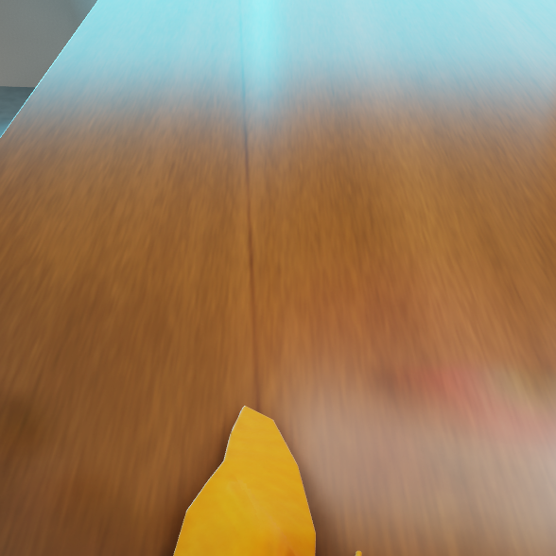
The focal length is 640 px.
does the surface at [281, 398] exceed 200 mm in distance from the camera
Yes
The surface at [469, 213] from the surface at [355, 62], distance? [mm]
approx 209 mm
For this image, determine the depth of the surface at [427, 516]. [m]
About 0.201 m from the camera.
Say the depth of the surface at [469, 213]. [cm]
It's 33.7 cm away.
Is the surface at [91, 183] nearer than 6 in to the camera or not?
No
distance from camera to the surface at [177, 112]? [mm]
It's 417 mm away.
